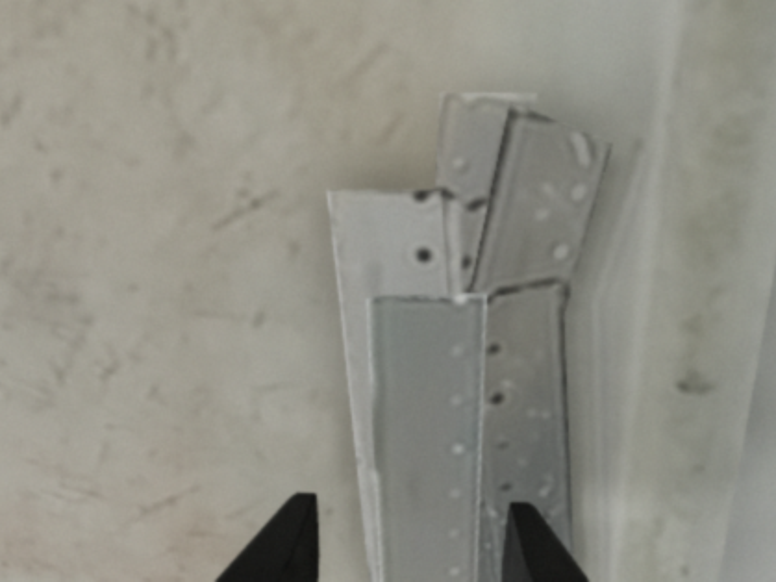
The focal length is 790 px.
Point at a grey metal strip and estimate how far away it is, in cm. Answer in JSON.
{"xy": [425, 332], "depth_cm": 9.8}
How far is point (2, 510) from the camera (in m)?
0.124
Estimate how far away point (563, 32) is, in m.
0.087
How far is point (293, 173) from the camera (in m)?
0.094
